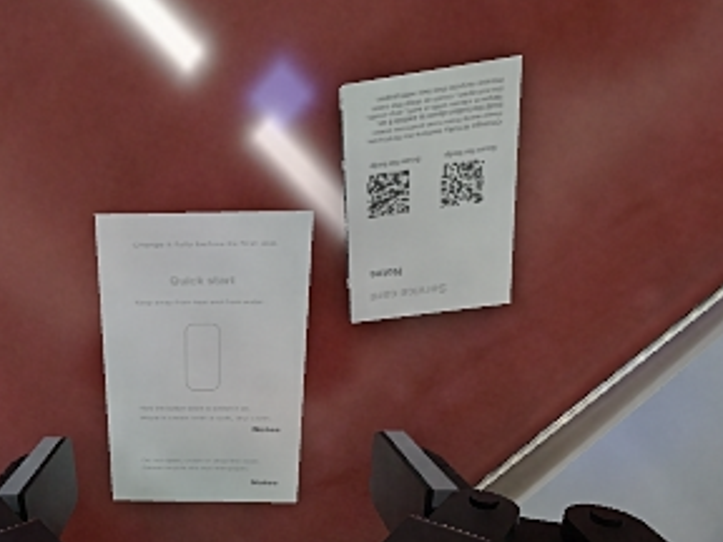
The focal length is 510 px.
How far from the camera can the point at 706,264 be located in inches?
8.52

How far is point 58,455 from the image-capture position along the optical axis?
0.359 feet

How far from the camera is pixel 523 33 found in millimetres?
193

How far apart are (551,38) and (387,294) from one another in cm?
8.3

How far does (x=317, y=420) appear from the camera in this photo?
0.185 metres

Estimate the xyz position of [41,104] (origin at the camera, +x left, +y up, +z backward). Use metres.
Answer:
(0.100, 0.053, -0.153)

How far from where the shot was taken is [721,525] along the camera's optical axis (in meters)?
1.265

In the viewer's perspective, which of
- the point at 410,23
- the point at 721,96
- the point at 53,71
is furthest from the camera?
the point at 721,96

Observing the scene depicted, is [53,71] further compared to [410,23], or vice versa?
[410,23]

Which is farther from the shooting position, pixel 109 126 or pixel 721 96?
pixel 721 96

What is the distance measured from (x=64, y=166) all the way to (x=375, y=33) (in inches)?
3.99

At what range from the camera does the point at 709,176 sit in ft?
0.699

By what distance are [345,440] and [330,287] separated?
0.056 m

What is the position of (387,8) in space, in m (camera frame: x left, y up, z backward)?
(0.000, 0.071, -0.182)

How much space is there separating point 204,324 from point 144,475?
0.203ft

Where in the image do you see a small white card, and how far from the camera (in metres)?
[400,176], 0.181 metres

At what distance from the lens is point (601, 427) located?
23.4 cm

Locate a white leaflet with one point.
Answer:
(227, 405)

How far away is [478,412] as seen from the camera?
201 millimetres
